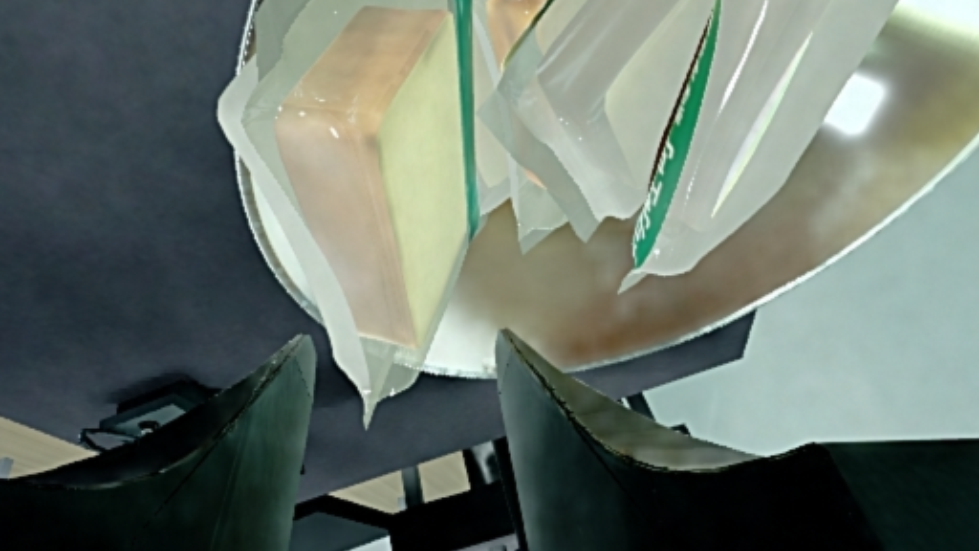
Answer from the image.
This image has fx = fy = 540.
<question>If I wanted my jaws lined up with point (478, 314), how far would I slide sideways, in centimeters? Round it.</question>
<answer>Should be 4 centimeters right.</answer>
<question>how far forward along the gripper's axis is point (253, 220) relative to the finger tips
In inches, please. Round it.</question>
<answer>Approximately 2 inches.</answer>
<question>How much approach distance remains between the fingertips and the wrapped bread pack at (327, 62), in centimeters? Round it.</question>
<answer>Estimated 3 centimeters.</answer>
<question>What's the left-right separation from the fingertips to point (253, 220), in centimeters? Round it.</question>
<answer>Just about 5 centimeters left.</answer>
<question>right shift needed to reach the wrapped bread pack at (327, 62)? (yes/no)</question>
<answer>No</answer>
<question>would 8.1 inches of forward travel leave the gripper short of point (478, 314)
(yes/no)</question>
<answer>No</answer>
